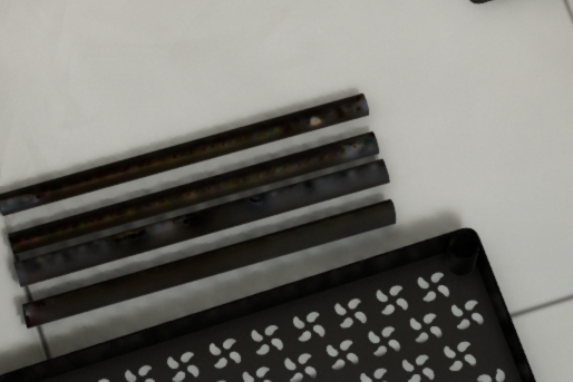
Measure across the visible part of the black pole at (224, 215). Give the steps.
Real size ≈ 28.1 cm
Edges: (16, 275), (387, 170)
Size in the image = √((387 - 16)² + (275 - 170)²) = 386 px
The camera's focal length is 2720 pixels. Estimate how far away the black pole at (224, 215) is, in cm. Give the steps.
Distance from the camera = focal length · real size / size in the image = 2720 · 28.1 / 386 = 198.0 cm
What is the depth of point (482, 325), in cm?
196.5
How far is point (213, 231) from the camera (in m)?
1.99
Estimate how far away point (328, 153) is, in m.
2.00
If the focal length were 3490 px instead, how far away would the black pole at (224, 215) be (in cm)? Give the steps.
Distance from the camera = focal length · real size / size in the image = 3490 · 28.1 / 386 = 254.1 cm
